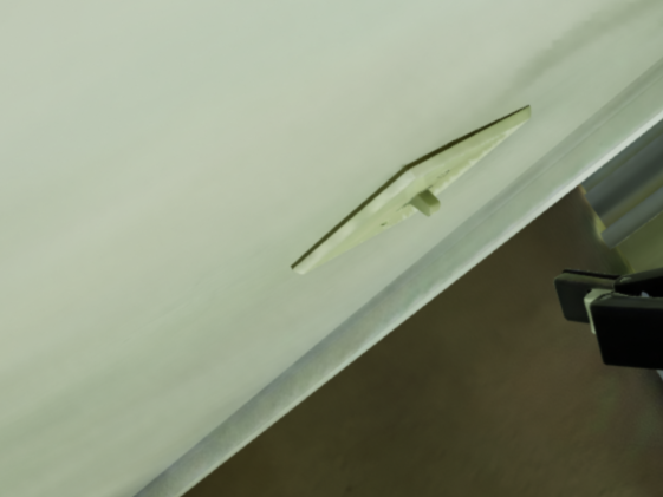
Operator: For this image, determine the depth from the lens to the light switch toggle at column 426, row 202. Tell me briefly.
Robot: Roughly 3.9 feet from the viewpoint.
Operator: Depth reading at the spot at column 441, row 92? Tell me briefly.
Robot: 3.3 feet or so.
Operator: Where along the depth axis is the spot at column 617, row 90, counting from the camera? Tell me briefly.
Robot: Maybe 4.2 feet.
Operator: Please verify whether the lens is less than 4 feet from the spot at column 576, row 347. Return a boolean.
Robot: False
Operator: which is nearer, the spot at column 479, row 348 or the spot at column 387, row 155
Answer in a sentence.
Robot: The closer one is the spot at column 387, row 155.
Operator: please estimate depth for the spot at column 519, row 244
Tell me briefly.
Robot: Roughly 8.8 feet.
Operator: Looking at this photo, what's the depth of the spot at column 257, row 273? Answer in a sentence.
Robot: The spot at column 257, row 273 sits about 3.9 feet away.
